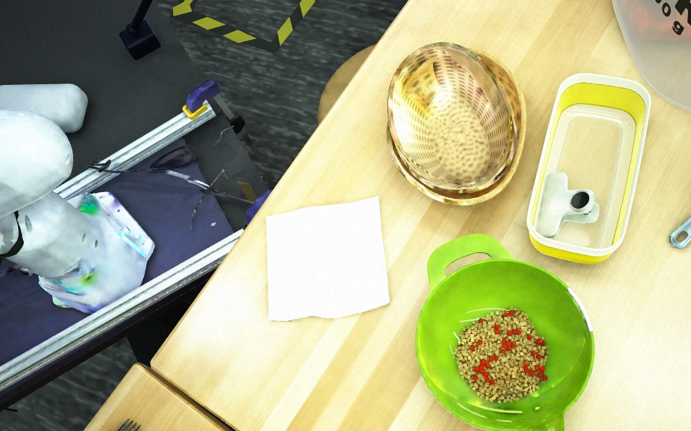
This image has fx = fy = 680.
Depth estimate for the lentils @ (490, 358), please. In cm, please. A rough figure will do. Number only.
78
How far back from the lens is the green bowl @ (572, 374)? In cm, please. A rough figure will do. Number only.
74
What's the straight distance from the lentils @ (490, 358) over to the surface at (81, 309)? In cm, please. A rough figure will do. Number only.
68
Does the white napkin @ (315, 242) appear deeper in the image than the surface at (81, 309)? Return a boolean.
false
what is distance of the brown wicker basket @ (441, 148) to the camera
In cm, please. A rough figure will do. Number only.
91
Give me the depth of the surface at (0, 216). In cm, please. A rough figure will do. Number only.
85
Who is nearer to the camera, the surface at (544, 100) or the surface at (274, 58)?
surface at (544, 100)
